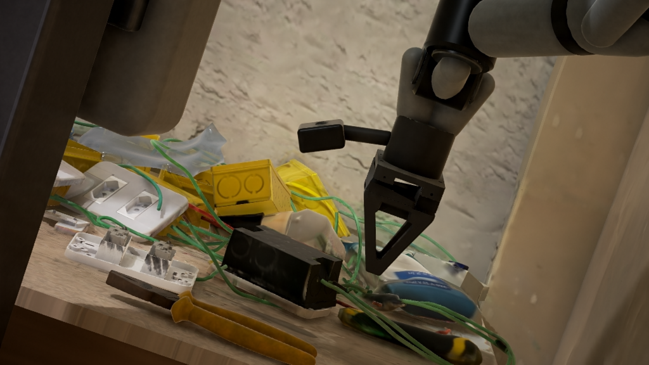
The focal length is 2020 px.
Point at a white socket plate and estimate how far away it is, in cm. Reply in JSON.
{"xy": [151, 269], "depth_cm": 191.2}
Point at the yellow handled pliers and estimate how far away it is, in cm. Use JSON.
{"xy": [291, 353], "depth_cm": 179.0}
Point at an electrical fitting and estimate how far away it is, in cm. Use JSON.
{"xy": [271, 299], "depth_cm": 198.1}
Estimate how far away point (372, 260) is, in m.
1.855
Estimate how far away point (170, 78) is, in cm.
151.3
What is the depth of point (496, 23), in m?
1.690
